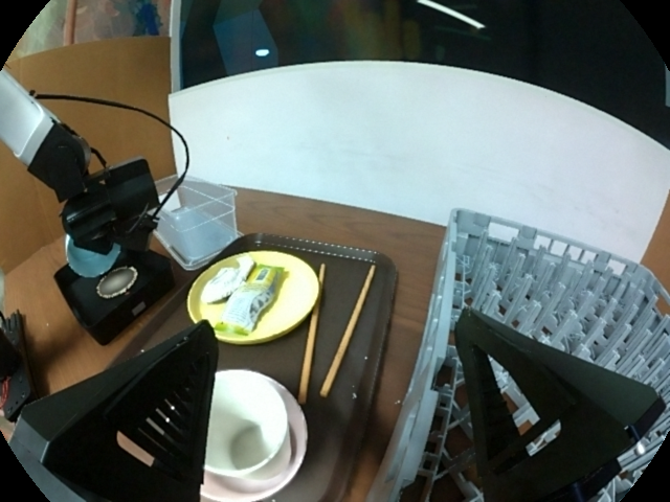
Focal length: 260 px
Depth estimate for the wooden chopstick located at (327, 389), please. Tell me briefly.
That's 23.7 centimetres.

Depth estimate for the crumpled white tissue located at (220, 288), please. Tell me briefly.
That's 34.8 centimetres.

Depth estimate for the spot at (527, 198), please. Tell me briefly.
That's 46.1 centimetres.

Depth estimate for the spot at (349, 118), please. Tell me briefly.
That's 55.7 centimetres.

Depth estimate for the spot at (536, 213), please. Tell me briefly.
That's 46.5 centimetres.

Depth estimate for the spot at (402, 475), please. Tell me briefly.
That's 10.0 centimetres.

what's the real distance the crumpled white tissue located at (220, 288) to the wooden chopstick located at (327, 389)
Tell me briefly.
21.0 centimetres

